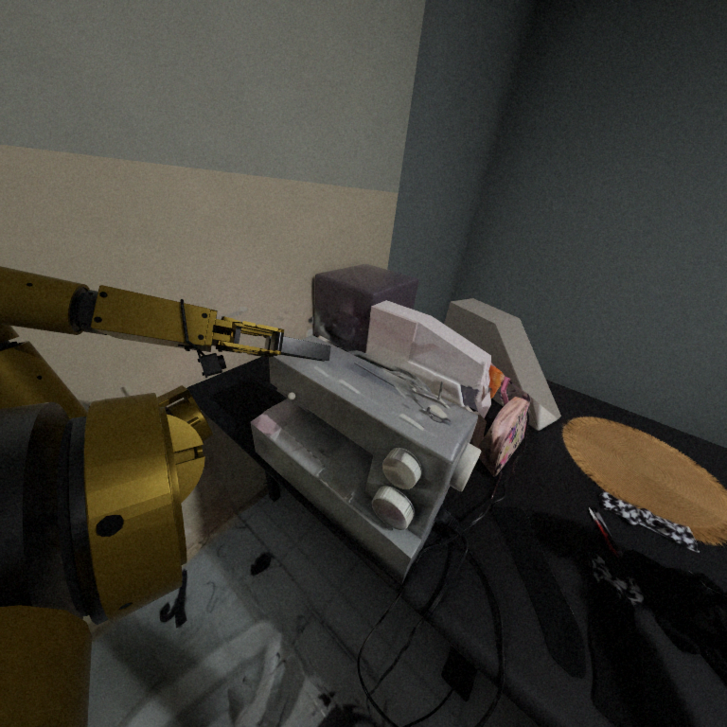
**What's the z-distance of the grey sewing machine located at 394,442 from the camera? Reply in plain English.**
Depth: 398mm.

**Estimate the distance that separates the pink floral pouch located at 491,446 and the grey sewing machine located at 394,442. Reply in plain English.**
I'd say 353mm.

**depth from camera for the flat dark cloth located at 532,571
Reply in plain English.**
494mm from the camera.

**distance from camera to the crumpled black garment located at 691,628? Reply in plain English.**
Somewhere near 441mm.

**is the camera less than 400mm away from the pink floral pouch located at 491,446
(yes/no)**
no

